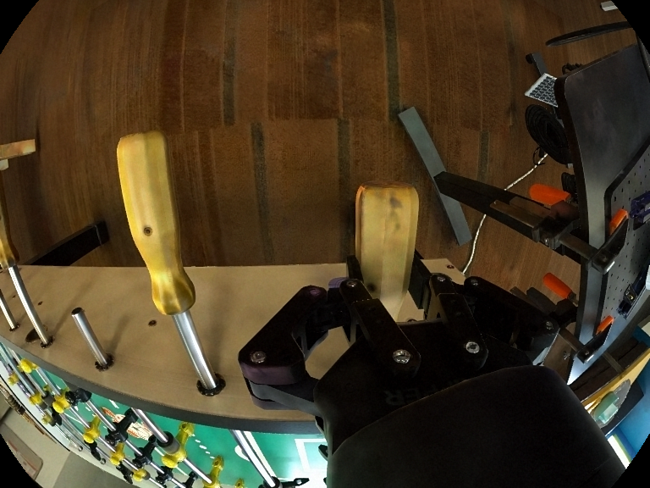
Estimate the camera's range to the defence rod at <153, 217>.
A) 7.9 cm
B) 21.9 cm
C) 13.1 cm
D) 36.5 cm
C
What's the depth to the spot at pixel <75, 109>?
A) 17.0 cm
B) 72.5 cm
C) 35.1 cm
B
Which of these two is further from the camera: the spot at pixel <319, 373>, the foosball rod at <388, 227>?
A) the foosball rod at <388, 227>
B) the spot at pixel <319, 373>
B
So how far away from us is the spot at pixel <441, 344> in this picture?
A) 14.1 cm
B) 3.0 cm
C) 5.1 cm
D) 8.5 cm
D
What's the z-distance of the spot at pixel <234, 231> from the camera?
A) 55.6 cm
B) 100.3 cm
B
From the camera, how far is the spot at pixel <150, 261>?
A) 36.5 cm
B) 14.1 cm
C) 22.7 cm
B
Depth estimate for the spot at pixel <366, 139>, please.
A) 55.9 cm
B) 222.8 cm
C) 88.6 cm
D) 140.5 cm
C
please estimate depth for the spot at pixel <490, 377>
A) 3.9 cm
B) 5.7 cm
A
